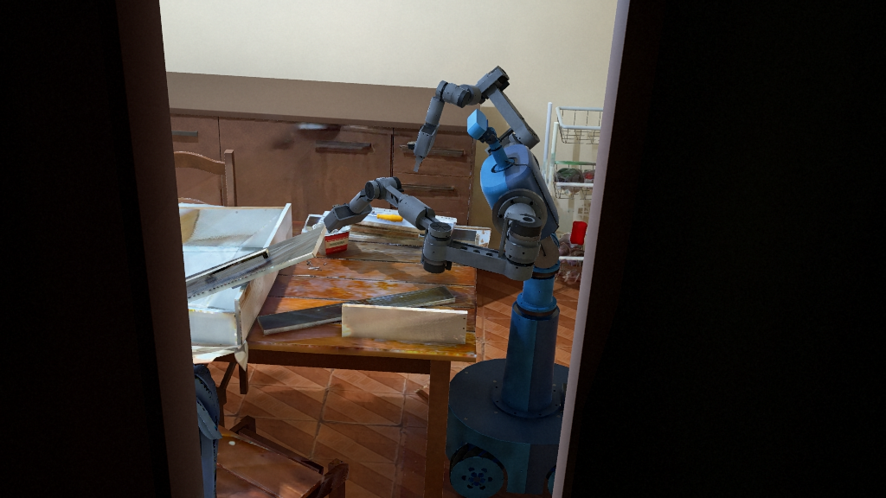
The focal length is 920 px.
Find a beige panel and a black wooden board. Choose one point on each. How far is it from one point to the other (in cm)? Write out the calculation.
Beige panel: at (384, 322), depth: about 258.8 cm
Black wooden board: at (272, 321), depth: about 264.0 cm
Offset in the image plane: about 32.5 cm
Depth offset = 264.0 - 258.8 = 5.2 cm
Distance = sqrt(offset in the image plane^2 + depth offset^2) = sqrt(32.5^2 + 5.2^2) = 32.9 cm
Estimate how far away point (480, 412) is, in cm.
321.5
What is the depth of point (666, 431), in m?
1.550
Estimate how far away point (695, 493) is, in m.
1.603
